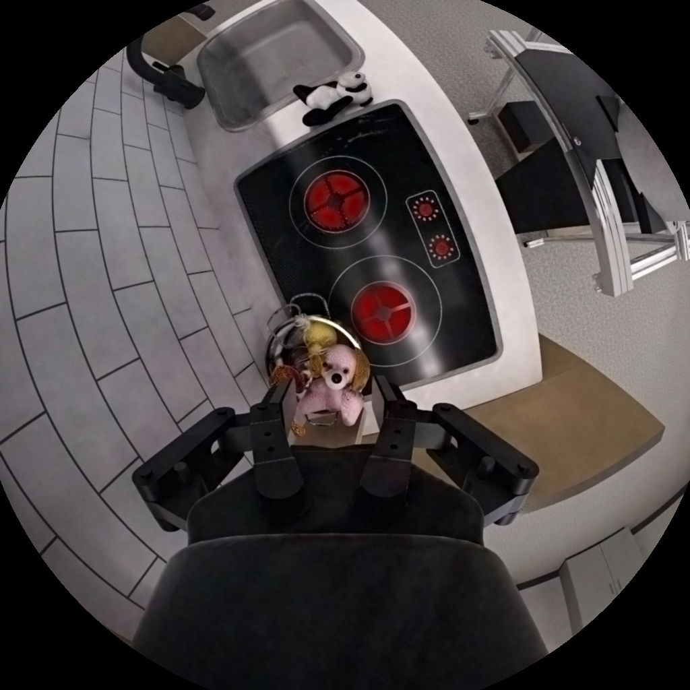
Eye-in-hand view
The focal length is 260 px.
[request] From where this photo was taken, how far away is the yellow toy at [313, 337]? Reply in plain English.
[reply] That's 20.9 cm.
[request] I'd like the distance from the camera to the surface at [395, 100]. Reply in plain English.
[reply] Depth: 15.8 cm.
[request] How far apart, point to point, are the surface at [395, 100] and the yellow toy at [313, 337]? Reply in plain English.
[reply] They're about 24.0 cm apart.
